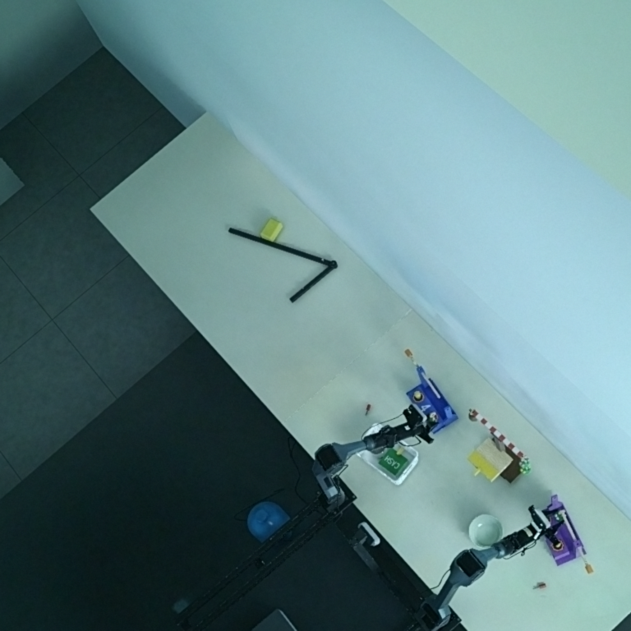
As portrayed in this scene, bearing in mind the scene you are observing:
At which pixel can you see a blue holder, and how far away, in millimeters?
[432, 396], 4517 millimeters

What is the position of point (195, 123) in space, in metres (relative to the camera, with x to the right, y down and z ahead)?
(-0.548, -0.880, 5.283)

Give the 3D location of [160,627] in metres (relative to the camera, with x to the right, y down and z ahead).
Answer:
(-0.693, 1.394, 5.152)

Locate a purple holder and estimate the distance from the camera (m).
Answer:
[568,536], 4.195 m

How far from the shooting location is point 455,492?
4.355m

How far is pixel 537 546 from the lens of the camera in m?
4.213

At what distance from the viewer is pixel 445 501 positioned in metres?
4.349

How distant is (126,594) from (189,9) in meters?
2.647

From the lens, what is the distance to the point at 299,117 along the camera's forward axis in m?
3.939

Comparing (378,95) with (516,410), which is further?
(516,410)

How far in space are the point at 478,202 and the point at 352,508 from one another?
98.30 inches

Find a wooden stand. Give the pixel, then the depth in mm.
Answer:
[498, 454], 4213 mm

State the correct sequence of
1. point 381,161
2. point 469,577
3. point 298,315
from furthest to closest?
point 298,315
point 469,577
point 381,161

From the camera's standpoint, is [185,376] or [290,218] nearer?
[290,218]

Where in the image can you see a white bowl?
(480,527)

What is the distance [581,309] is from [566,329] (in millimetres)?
237

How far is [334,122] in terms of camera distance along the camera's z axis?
359.6 cm

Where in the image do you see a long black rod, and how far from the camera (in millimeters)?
[248,236], 4968 millimeters

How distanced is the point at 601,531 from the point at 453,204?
1.617 m

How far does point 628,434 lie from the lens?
3.395 metres

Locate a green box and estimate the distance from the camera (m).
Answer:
[392, 459], 4.417 m

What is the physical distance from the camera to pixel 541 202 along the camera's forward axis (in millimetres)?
2619

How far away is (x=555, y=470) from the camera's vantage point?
4.310 meters
